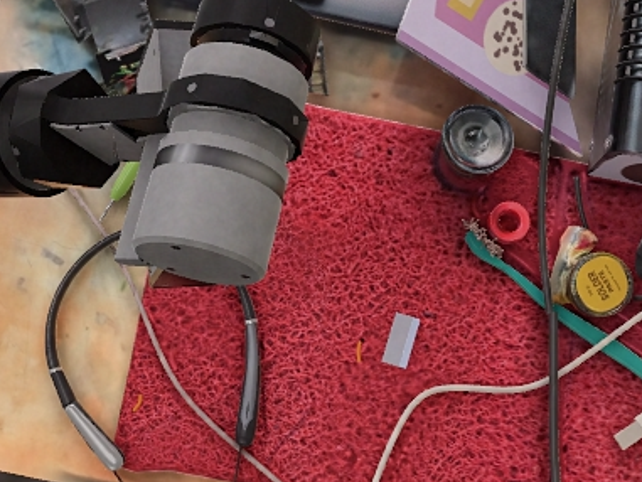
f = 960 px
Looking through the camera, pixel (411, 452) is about 28 in away.
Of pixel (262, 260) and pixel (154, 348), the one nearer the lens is pixel (262, 260).
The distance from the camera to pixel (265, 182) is 15 in.
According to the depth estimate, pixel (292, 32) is 16 in from the camera.
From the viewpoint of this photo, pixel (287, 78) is 16 in away.
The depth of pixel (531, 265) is 29 in.
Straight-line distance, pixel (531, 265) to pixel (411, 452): 7 in.
